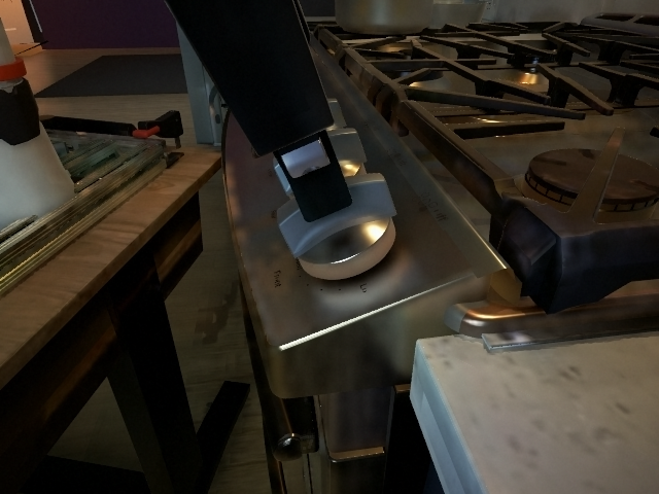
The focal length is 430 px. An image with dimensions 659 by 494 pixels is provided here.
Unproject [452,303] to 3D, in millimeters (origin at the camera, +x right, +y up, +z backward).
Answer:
(53, -24, -184)

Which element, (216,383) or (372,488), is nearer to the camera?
(372,488)

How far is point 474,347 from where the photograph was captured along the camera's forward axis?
17.7 cm

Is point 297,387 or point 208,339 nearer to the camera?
point 297,387

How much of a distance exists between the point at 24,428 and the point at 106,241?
0.702 feet

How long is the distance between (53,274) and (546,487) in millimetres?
497

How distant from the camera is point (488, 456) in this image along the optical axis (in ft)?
0.45

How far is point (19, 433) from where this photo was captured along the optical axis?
0.42m

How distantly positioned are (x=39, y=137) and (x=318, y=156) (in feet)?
1.56

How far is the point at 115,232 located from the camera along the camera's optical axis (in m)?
0.54

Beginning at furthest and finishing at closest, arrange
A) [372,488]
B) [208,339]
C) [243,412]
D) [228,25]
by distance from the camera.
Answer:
1. [208,339]
2. [243,412]
3. [372,488]
4. [228,25]

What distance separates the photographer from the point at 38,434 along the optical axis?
446 millimetres

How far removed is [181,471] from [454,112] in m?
0.78

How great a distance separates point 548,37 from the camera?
67.4cm

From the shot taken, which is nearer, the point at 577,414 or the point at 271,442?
the point at 577,414

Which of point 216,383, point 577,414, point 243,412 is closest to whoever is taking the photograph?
point 577,414

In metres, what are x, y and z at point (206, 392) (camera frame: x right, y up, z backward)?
(-0.357, -0.423, -1.236)

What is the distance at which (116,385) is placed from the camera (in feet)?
2.06

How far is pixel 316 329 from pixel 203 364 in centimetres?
124.7

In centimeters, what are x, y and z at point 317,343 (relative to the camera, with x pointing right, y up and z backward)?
(-0.5, -4.2, -18.5)

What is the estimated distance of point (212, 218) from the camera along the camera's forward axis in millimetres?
2094

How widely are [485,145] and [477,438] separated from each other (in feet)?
1.28

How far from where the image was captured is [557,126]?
293mm
